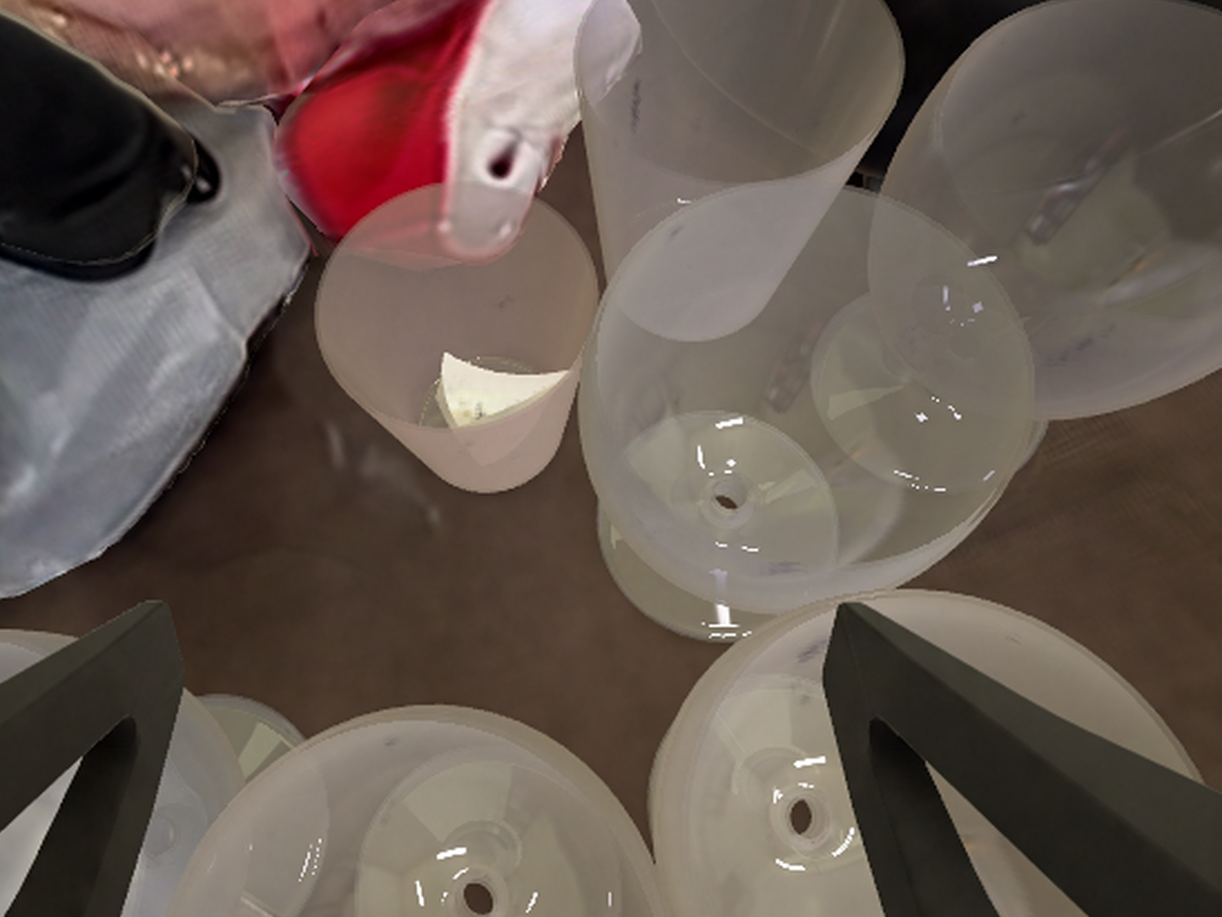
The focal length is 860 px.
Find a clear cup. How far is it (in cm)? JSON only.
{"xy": [402, 293], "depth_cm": 22.4}
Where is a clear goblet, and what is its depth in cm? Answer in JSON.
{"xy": [723, 311], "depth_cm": 19.7}
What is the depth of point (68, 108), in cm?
21.6
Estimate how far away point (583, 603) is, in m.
0.24
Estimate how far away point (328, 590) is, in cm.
24.5
